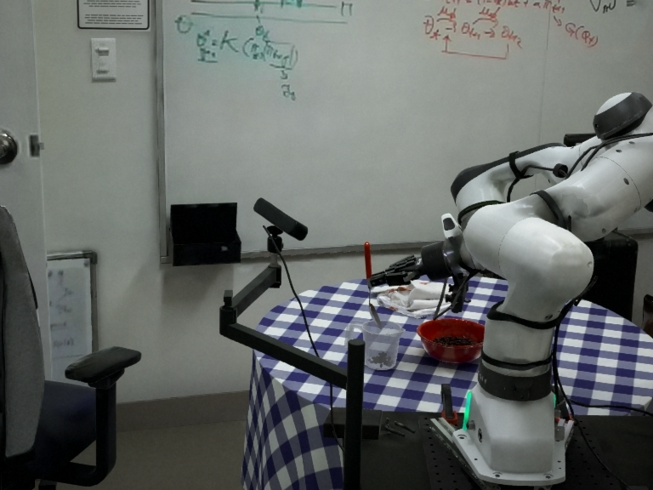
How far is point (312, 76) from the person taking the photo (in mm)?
3668

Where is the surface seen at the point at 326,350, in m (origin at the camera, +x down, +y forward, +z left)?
(0.229, 2.657, 0.001)

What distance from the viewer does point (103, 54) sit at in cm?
349.2

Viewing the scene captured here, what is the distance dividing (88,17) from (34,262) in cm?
71.3

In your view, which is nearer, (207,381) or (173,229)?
(173,229)

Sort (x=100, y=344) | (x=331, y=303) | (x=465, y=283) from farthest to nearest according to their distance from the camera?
(x=100, y=344) > (x=331, y=303) > (x=465, y=283)

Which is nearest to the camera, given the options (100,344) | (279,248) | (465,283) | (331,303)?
(279,248)

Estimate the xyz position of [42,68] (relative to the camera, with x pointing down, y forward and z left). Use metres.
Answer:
(-0.503, 3.468, 0.809)

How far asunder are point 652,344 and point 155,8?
1696 millimetres

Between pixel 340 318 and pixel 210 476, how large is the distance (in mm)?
1003

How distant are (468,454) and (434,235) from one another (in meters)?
2.015

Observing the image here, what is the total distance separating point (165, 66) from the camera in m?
3.544

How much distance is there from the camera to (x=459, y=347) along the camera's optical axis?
8.367 feet

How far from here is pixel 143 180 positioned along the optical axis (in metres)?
3.645

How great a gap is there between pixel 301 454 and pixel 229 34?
1.535 metres

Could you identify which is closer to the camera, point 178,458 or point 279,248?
point 279,248

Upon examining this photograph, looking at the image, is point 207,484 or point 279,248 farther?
point 207,484

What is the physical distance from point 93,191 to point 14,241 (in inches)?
45.31

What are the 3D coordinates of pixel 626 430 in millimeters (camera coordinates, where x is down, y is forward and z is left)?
(332, 2173, -536)

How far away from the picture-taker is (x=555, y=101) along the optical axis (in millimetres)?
3905

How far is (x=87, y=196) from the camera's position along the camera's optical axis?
3.615 m

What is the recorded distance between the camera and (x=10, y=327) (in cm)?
256.3

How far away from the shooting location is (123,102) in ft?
11.673
